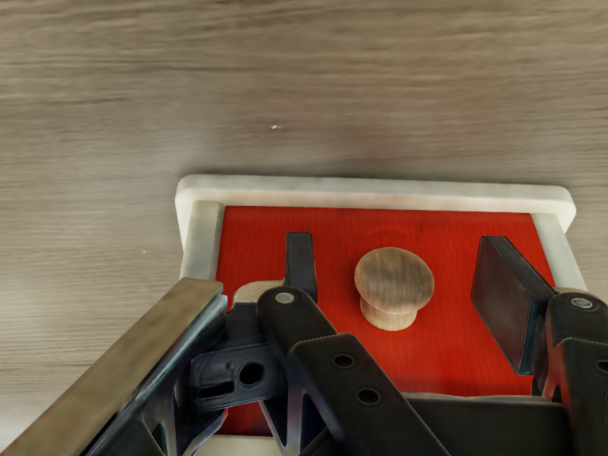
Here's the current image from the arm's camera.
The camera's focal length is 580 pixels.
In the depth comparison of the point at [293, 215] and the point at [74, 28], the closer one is the point at [74, 28].
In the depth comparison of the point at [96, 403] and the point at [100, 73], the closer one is the point at [96, 403].
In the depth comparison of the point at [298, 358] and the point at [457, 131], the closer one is the point at [298, 358].
